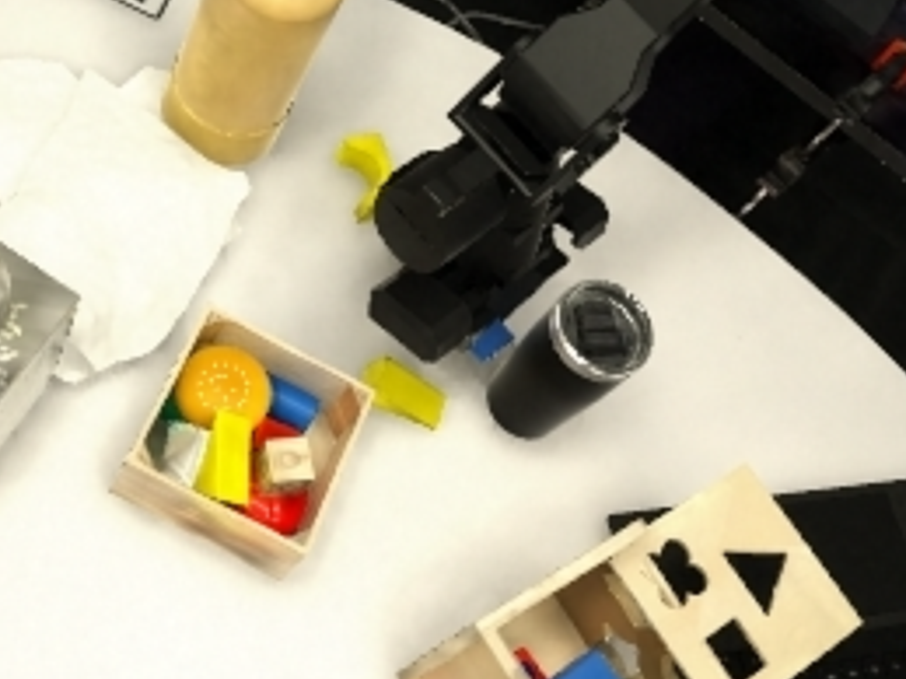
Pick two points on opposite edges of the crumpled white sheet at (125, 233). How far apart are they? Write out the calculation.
Actual size ≈ 14.5 cm
Opposite edges: (35, 160), (195, 290)
Apparent size = √((195 − 35)² + (290 − 160)²) = 206 px
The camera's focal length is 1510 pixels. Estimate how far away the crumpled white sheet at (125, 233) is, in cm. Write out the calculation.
Distance = focal length × actual size ÷ apparent size = 1510 × 14.5 ÷ 206 = 106.3 cm
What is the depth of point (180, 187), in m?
1.095
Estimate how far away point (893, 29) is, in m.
1.204
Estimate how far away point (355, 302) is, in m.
1.133
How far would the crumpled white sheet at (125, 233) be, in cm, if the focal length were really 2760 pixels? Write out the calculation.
Distance = focal length × actual size ÷ apparent size = 2760 × 14.5 ÷ 206 = 194.3 cm
